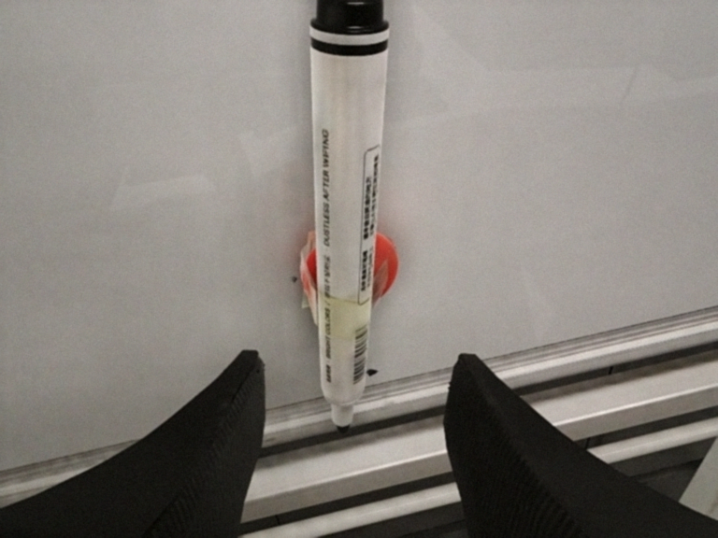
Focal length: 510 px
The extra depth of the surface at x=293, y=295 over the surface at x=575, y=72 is 0.030 m.
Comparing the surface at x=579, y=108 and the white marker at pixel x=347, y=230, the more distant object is the surface at x=579, y=108.
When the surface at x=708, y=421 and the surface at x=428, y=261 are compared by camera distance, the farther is the surface at x=708, y=421.
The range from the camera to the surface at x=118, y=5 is 0.108 m.
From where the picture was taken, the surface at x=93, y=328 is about 0.160 m away.
